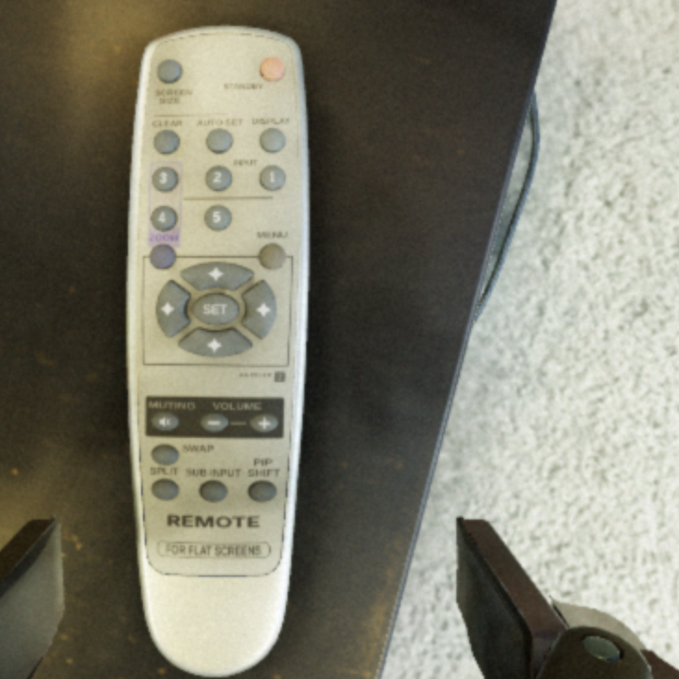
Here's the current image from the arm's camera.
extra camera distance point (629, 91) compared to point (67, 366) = 16.4 inches.
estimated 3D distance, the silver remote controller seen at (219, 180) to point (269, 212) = 0.6 inches.
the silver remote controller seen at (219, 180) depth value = 5.7 inches.
